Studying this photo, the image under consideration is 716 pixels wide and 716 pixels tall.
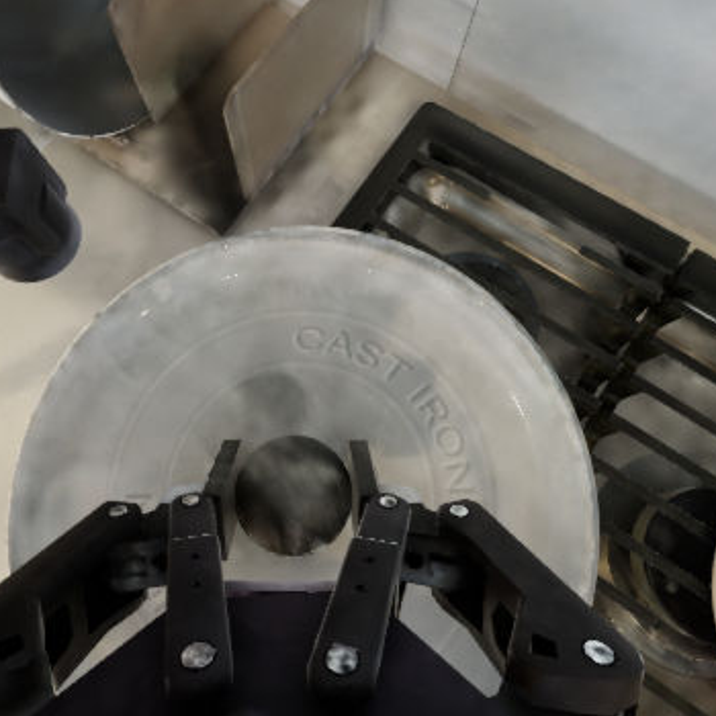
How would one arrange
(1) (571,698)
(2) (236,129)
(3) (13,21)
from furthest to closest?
1. (3) (13,21)
2. (2) (236,129)
3. (1) (571,698)

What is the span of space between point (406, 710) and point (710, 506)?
0.428 m

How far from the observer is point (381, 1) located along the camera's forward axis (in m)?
0.475

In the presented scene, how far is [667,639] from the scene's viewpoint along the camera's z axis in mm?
439

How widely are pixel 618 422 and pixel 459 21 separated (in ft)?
1.125

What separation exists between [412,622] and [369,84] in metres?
0.478

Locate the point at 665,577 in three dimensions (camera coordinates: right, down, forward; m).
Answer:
(0.222, 0.159, 0.423)

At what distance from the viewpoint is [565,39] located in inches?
16.39

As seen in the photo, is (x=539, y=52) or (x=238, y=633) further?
(x=539, y=52)

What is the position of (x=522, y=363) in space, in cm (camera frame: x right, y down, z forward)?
(6.4, 0.1, 22.3)

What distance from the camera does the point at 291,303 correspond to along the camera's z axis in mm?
234

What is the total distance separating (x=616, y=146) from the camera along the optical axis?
47.5 cm

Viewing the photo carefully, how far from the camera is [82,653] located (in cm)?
13.1

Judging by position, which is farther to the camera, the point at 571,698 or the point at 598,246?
the point at 598,246

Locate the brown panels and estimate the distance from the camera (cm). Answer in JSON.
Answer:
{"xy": [176, 23], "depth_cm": 43.2}

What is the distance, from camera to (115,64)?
1.608 ft

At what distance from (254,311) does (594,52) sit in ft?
1.154

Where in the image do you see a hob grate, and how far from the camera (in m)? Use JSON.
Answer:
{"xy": [596, 422], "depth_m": 0.422}

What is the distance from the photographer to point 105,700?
96mm
